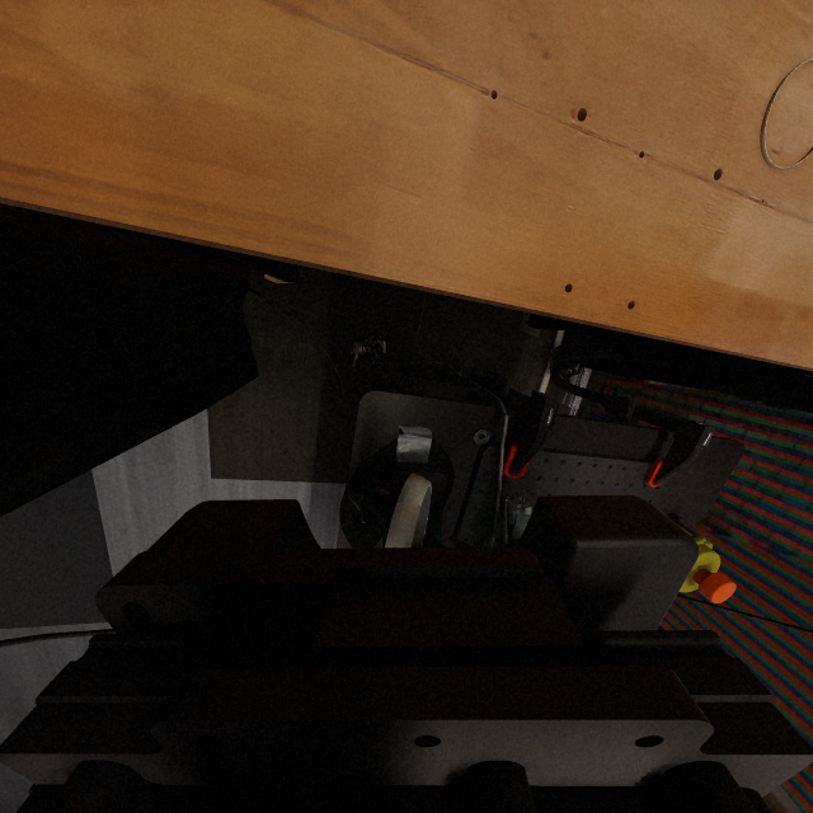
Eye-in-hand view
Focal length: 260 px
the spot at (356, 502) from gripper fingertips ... 5.3 inches
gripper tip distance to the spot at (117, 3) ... 14.2 inches
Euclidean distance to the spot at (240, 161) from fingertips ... 11.1 inches
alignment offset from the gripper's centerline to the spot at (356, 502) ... left: 2.2 inches, down: 2.6 inches
